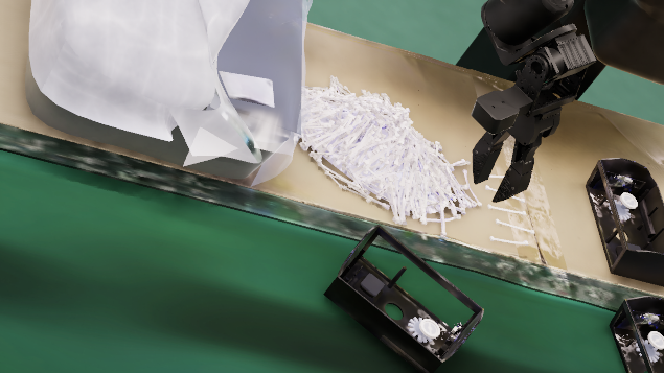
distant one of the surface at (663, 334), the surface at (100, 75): The surface at (663, 334)
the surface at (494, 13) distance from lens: 2.43 m
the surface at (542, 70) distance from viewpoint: 2.37 m
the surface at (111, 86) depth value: 2.31 m
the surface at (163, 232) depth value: 2.38 m
